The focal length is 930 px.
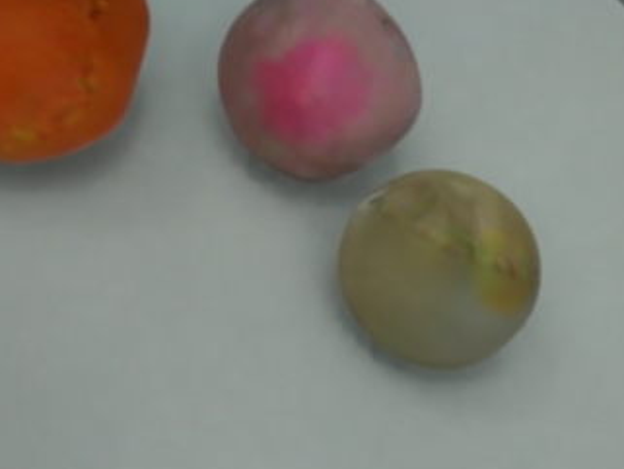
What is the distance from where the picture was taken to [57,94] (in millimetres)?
279

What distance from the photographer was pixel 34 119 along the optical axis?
0.279 metres

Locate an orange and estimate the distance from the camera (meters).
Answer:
[43,55], 0.276 meters

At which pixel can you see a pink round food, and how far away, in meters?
(341, 108), 0.307 meters

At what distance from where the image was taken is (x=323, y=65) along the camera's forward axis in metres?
0.306

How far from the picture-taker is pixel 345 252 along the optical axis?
0.306m

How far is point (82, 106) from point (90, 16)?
0.026 metres

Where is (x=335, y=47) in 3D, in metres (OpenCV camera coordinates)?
(0.008, -0.060, 0.309)

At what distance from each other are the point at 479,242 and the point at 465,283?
1.4 centimetres

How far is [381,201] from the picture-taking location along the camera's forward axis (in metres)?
0.302

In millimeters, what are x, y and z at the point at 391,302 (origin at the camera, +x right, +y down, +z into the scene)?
(25, 21, 288)

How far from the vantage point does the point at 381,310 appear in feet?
0.958

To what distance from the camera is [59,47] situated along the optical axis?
0.278m

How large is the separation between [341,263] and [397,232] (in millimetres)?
27

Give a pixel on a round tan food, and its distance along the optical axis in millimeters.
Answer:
(436, 234), 286 millimeters

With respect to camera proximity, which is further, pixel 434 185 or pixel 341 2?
pixel 341 2

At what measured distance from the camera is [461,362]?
303 millimetres

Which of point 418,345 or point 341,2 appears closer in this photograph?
point 418,345

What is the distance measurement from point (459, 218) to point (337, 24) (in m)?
0.078
